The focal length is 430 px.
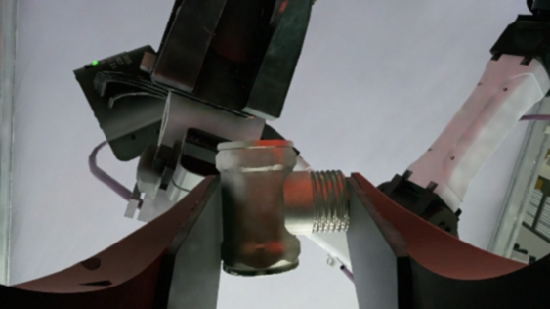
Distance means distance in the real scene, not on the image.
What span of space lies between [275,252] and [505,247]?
3.226 ft

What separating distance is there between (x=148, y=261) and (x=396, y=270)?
4.6 centimetres

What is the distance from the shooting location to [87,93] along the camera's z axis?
287 millimetres

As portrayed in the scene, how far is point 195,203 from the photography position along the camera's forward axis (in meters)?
0.117

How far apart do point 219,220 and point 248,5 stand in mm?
153

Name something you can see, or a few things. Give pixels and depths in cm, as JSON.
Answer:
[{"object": "metal pipe fitting", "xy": [291, 206], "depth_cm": 13.4}]

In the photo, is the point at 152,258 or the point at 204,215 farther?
the point at 204,215

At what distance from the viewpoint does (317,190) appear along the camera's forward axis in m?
0.135

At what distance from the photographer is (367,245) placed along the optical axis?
4.24 inches

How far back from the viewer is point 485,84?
510 mm

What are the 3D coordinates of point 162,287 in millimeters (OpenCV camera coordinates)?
(-21, 25, 83)

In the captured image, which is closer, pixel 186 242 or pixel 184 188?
pixel 186 242

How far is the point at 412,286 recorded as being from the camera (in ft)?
0.258

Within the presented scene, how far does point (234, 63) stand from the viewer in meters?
0.249

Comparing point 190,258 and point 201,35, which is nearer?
point 190,258

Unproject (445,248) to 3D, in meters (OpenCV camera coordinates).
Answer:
(0.032, 0.018, 0.080)

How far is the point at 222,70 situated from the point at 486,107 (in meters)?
0.373

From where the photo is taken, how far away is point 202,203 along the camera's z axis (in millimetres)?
118
